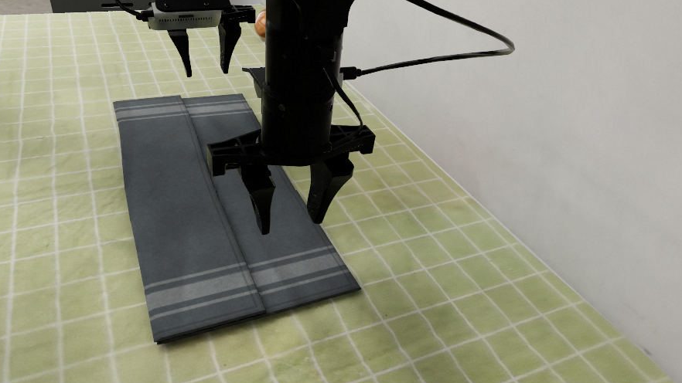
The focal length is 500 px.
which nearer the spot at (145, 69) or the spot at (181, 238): The spot at (181, 238).
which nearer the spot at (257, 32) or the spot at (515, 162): The spot at (515, 162).
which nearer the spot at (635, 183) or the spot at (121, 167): The spot at (635, 183).
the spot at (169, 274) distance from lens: 477mm.
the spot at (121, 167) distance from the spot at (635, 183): 571mm.
